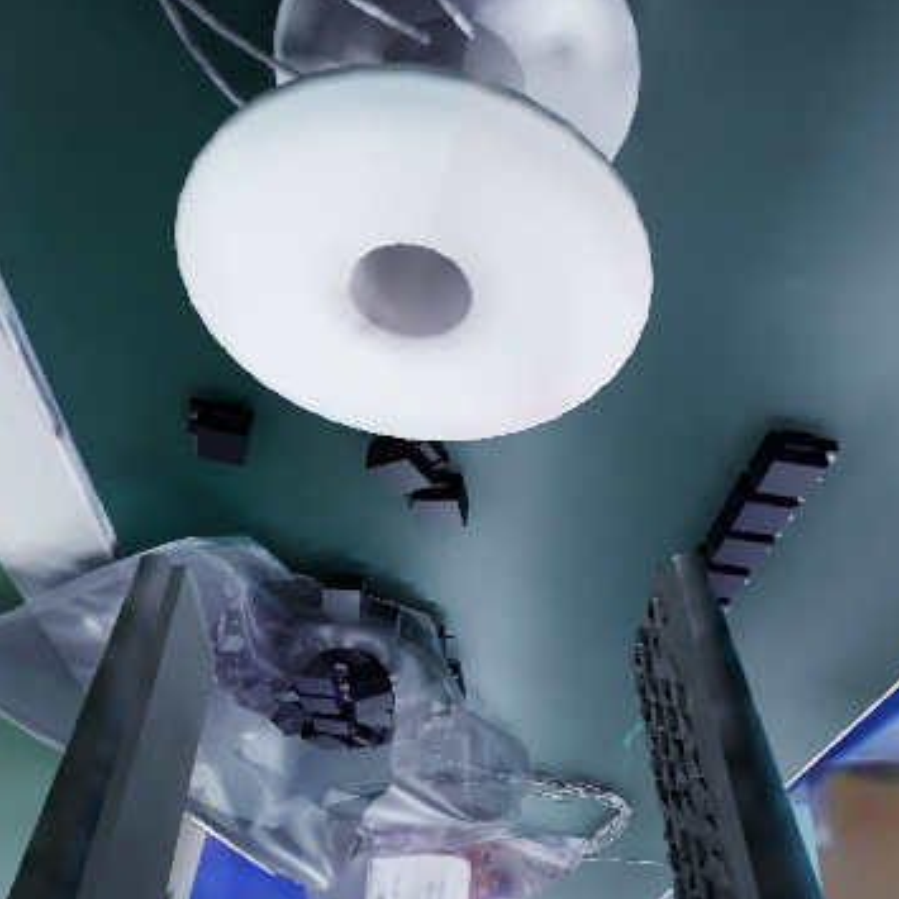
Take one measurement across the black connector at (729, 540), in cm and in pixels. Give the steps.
Real size ≈ 1.7 cm
Edge pixels: (707, 532), (764, 554)
Size in the image = √((764 − 707)² + (554 − 532)²) = 61 px
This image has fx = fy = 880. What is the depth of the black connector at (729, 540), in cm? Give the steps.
Distance from the camera = focal length × real size ÷ size in the image = 880 × 1.7 ÷ 61 = 24.5 cm
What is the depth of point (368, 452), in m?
0.256
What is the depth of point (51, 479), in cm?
28.6
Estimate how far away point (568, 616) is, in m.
0.326
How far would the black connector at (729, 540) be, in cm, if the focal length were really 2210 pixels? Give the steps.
Distance from the camera = focal length × real size ÷ size in the image = 2210 × 1.7 ÷ 61 = 61.6 cm
